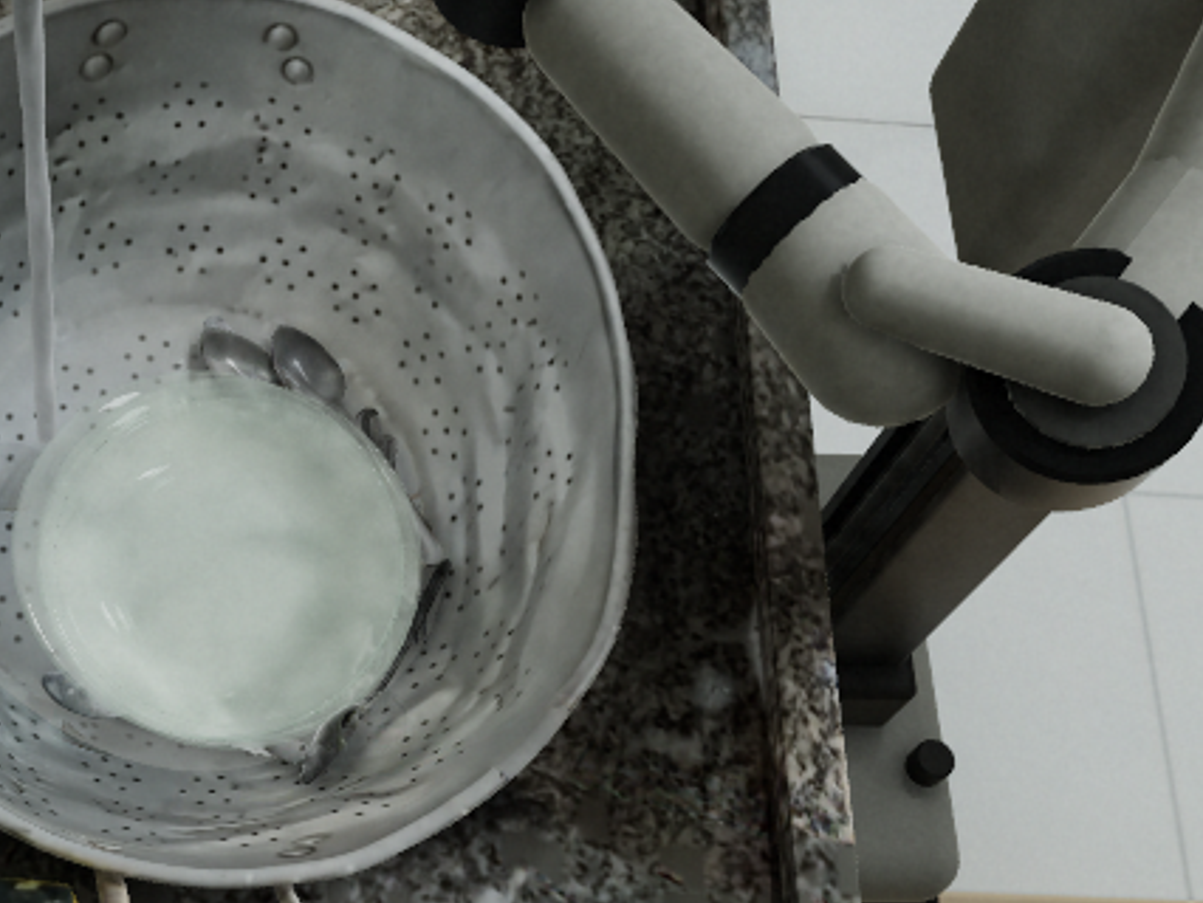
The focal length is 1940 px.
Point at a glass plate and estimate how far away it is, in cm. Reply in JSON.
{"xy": [173, 622], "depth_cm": 112.0}
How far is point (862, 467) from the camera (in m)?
1.61
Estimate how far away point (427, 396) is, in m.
1.19
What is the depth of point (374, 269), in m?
1.18
